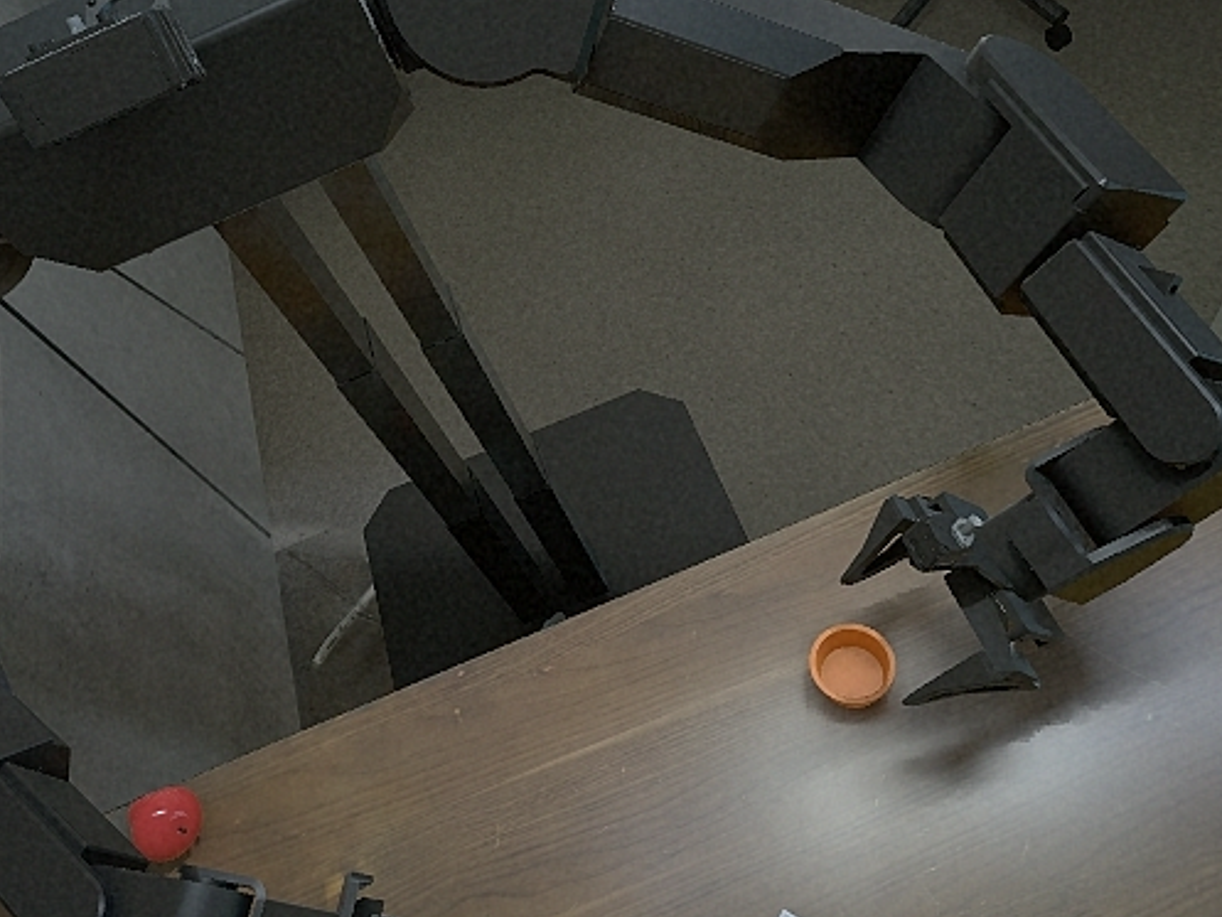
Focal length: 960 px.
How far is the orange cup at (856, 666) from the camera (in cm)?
67.8
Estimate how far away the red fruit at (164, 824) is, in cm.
75.7
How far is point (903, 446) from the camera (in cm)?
177.0
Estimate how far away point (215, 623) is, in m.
1.65
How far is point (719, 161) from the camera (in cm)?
226.5
